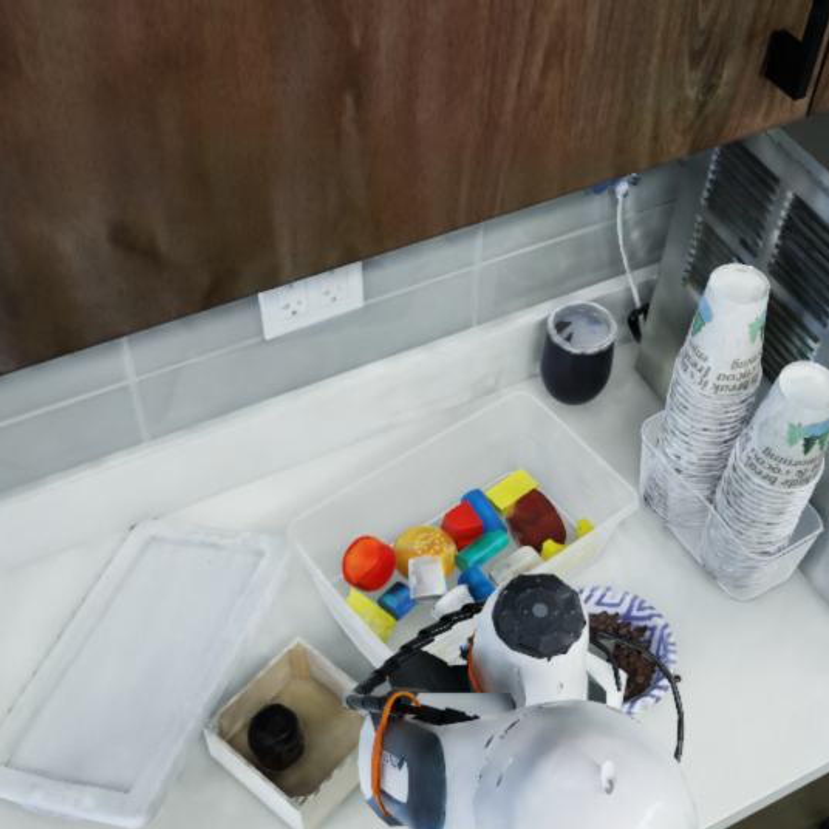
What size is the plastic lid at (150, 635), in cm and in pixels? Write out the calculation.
True span ~ 33.6 cm
Opposite edges: (52, 815), (209, 527)
Span in pixels = sqrt((209 - 52)**2 + (815 - 527)**2) = 328 px
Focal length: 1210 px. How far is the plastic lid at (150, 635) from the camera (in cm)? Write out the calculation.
Distance from the camera = focal length * true span / span in pixels = 1210 * 33.6 / 328 = 124.0 cm
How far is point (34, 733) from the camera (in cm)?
118.4
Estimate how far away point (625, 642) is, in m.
0.986
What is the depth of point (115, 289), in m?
0.692
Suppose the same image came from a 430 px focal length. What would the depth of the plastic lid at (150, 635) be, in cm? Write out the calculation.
Distance from the camera = focal length * true span / span in pixels = 430 * 33.6 / 328 = 44.0 cm
